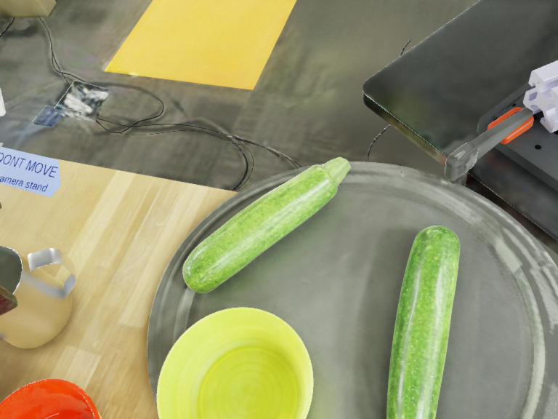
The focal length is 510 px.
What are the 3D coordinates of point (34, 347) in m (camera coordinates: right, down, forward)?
(-0.235, 0.132, 0.493)

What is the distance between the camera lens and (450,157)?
1.500ft

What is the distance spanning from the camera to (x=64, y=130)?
178.4 cm

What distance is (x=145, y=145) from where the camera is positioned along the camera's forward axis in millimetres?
1667

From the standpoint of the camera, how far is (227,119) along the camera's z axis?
1656 mm

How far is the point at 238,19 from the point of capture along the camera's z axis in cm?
191.7

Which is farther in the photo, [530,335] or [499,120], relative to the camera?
[499,120]

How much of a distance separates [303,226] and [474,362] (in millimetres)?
193

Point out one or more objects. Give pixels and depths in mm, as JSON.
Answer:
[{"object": "green zucchini", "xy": [439, 258], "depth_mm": 412}]

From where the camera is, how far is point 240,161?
1.553 m

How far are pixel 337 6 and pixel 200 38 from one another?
0.514 meters

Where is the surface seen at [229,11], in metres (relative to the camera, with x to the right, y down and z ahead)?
(-0.186, -0.752, 1.953)

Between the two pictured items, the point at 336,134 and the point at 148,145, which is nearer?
the point at 336,134

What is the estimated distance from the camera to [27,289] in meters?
0.443

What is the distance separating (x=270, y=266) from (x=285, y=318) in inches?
2.15

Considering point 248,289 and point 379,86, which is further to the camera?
point 379,86

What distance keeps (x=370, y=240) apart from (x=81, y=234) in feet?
1.011

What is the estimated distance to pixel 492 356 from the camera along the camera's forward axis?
40.5 cm
